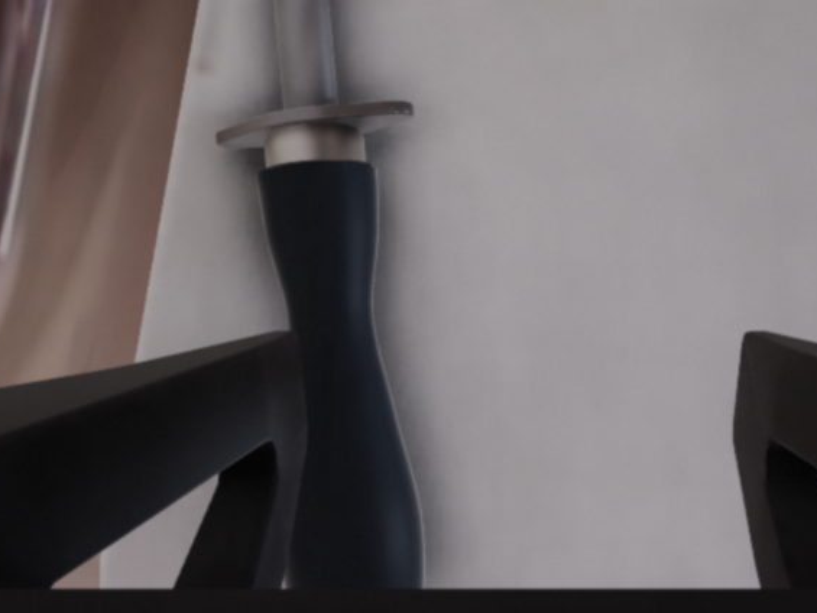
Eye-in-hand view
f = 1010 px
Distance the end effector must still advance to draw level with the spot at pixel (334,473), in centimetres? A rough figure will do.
5 cm
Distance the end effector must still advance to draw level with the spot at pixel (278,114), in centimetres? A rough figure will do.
8 cm
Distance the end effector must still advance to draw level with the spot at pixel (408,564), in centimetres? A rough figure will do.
4 cm
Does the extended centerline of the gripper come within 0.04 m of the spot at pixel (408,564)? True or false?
false
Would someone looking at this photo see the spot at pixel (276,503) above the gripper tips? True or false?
false
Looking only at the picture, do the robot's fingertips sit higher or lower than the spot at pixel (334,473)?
higher
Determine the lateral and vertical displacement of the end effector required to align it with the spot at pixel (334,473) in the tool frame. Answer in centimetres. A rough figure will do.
3 cm to the left, 4 cm down
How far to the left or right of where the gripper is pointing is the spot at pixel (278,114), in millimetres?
43 mm to the left
